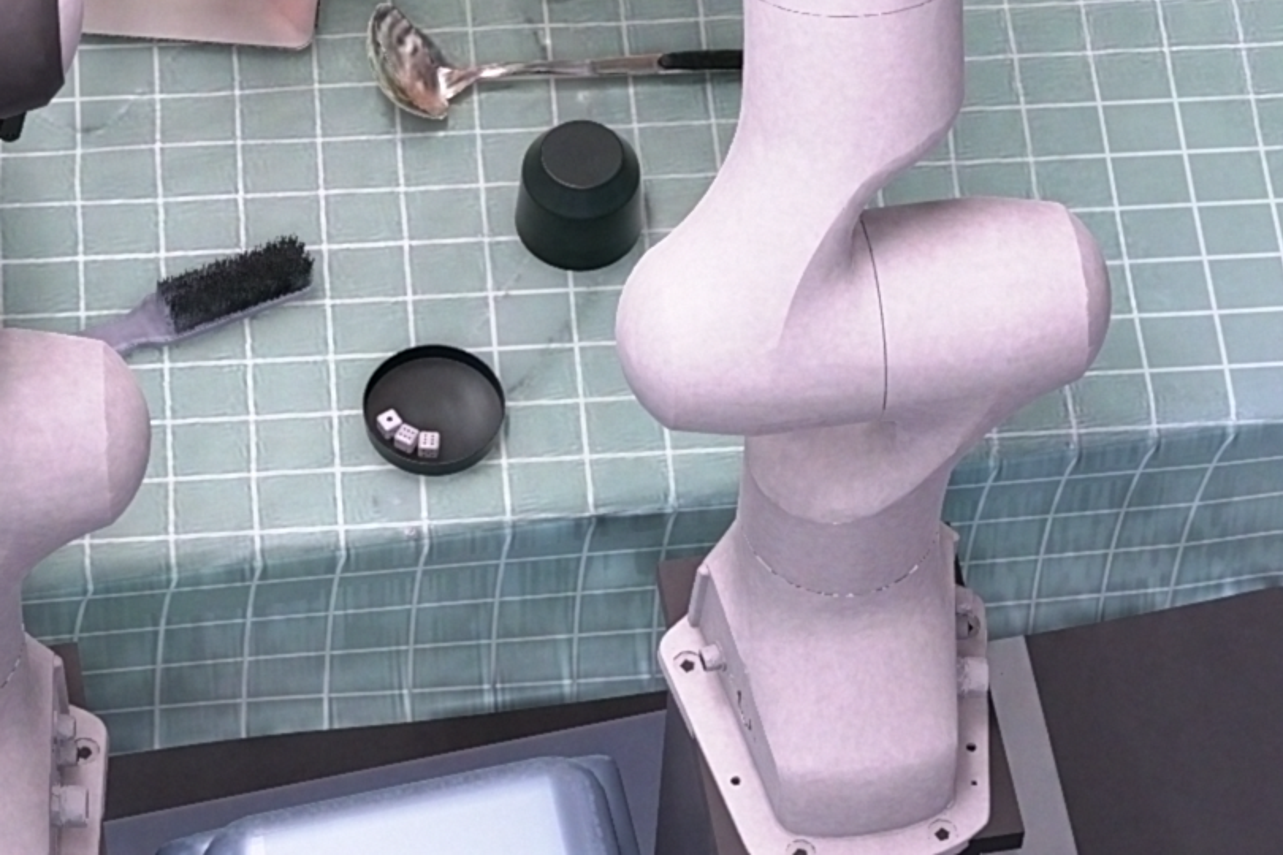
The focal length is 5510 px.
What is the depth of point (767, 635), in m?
3.003
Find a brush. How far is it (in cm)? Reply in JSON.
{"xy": [270, 281], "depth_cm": 321.4}
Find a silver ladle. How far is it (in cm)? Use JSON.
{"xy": [390, 62], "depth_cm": 331.9}
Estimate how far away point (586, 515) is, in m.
3.171
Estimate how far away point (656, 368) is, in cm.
278.9
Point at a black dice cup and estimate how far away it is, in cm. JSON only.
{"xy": [571, 212], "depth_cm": 322.0}
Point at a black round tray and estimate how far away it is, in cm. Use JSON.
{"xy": [472, 393], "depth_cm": 320.6}
